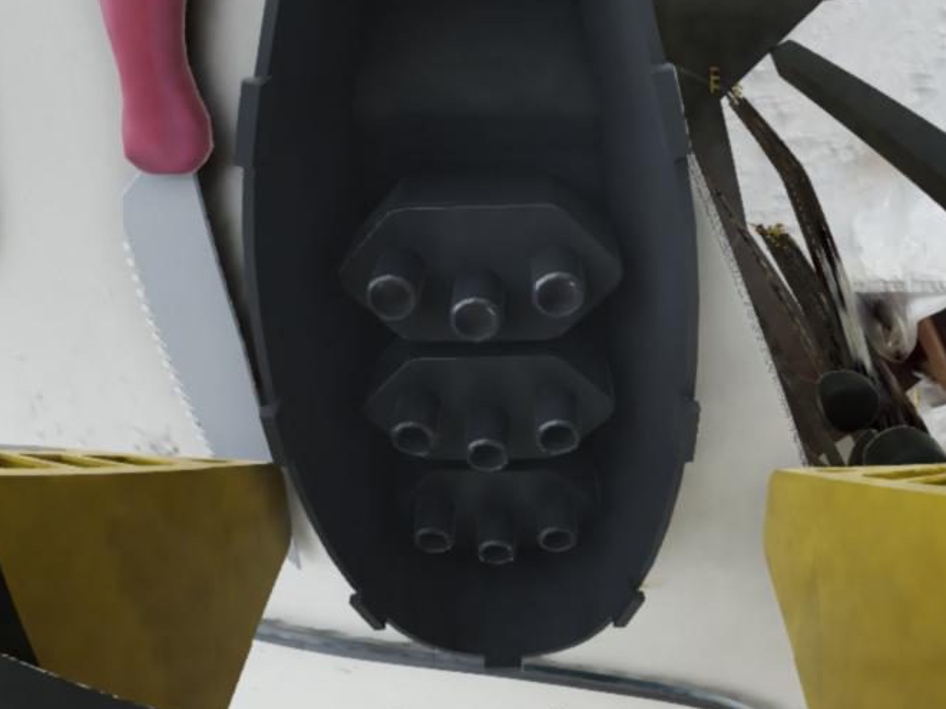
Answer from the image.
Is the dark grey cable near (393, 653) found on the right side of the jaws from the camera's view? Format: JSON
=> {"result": false}
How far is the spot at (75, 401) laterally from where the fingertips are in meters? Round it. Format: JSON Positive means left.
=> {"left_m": 0.11}
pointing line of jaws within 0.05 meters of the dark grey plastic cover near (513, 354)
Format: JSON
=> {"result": true}
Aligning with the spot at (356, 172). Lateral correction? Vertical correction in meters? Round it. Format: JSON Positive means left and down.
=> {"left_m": 0.02, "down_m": -0.05}
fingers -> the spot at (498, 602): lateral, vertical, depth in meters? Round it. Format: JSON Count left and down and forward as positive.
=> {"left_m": 0.01, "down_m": 0.03, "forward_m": 0.02}
